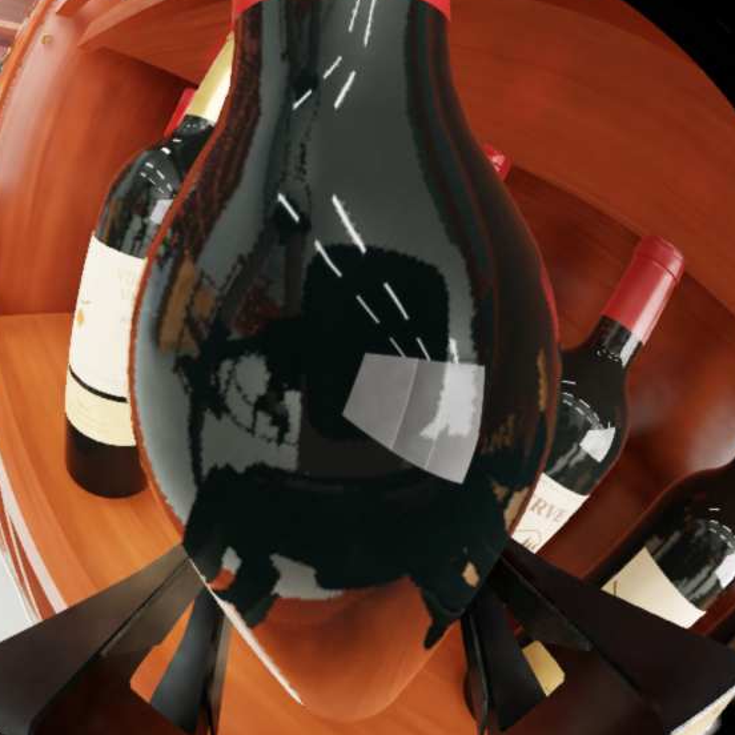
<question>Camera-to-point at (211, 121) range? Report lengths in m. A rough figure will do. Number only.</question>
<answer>0.14</answer>
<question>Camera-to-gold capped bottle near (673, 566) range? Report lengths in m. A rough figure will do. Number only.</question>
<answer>0.12</answer>
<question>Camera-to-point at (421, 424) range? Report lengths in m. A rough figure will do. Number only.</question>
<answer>0.03</answer>
